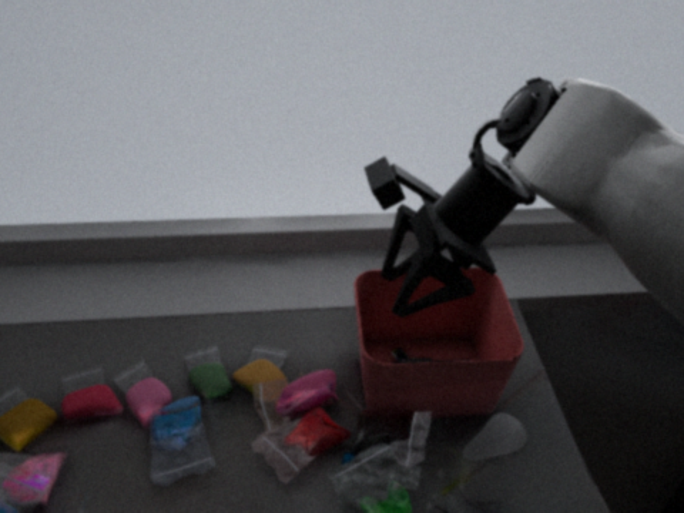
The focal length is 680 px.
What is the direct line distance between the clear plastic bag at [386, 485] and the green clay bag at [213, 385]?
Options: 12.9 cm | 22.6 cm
22.6 cm
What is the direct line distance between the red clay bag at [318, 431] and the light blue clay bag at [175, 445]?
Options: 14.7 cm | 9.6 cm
14.7 cm
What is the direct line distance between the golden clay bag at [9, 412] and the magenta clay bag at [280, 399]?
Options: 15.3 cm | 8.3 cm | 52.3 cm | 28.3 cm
28.3 cm
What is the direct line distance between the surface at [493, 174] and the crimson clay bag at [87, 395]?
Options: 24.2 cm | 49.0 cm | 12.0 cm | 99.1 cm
49.0 cm
